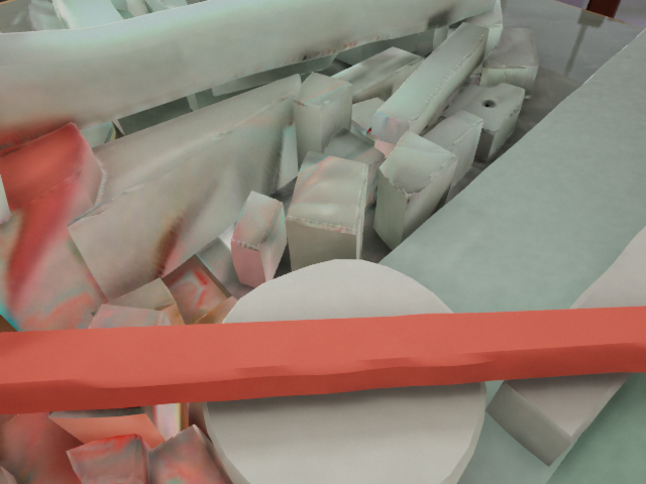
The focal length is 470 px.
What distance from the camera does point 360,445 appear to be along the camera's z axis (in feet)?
0.36

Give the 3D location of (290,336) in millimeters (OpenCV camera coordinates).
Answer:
(-8, 23, 117)

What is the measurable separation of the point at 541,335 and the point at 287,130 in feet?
0.46

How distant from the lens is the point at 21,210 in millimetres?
135

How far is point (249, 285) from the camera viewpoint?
18.5cm

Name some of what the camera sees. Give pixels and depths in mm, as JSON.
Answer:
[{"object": "thin salmon-red strip", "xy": [262, 362], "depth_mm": 109}]

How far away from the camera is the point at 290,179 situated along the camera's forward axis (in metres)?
0.23

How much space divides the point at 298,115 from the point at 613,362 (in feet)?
0.49

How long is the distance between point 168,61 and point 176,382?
0.12m

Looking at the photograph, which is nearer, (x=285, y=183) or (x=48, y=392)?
(x=48, y=392)

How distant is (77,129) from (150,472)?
11.2 centimetres

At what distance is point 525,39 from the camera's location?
28.4 cm

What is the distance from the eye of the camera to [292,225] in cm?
16.3

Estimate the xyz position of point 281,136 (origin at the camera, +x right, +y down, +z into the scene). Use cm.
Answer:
(-1.9, -4.7, 20.8)

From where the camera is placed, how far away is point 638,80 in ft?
0.83

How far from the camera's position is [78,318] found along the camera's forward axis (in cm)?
16.8

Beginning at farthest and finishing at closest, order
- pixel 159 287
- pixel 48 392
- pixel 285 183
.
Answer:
pixel 285 183 > pixel 159 287 > pixel 48 392
